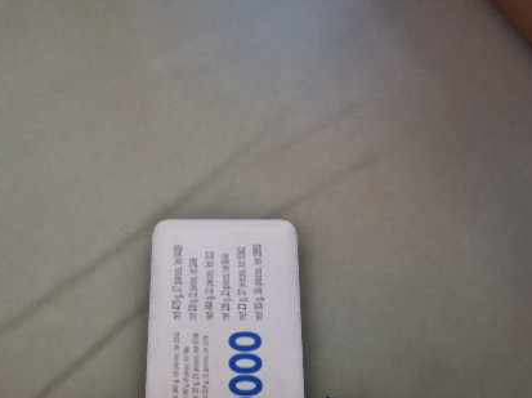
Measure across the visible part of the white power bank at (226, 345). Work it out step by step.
Real span ~ 6.5 cm
Opposite edges: (148, 345), (301, 345)
Span in the image = 301 - 148 = 153 px
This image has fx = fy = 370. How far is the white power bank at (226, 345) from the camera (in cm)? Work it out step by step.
Distance from the camera = focal length * real span / span in the image = 370 * 6.5 / 153 = 15.7 cm
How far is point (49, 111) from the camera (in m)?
0.212
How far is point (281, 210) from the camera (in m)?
0.199
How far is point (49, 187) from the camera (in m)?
0.202
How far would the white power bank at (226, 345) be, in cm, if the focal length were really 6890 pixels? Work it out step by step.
Distance from the camera = focal length * real span / span in the image = 6890 * 6.5 / 153 = 292.7 cm
